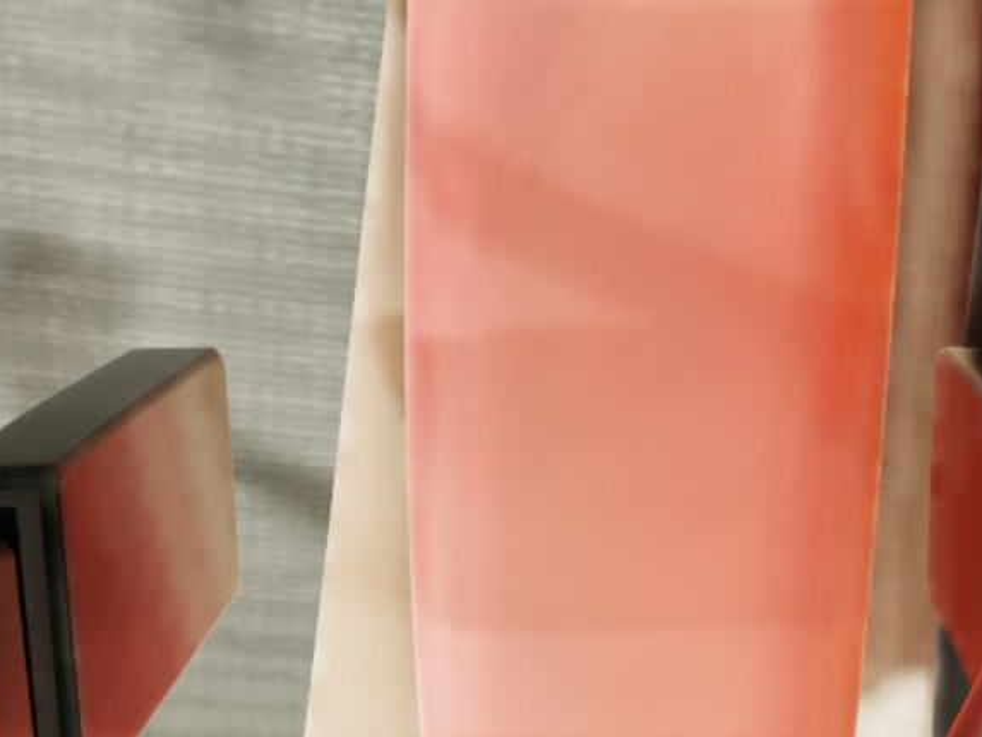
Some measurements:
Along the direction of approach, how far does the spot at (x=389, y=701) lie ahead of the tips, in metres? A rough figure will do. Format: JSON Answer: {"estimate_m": 0.03}
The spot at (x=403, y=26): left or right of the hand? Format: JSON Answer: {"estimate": "left"}
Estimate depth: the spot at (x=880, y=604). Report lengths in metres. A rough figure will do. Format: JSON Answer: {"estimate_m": 0.16}
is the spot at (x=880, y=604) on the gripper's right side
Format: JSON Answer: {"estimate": true}
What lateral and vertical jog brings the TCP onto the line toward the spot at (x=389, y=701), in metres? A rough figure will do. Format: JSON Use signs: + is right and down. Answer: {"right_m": -0.02, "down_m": 0.04}
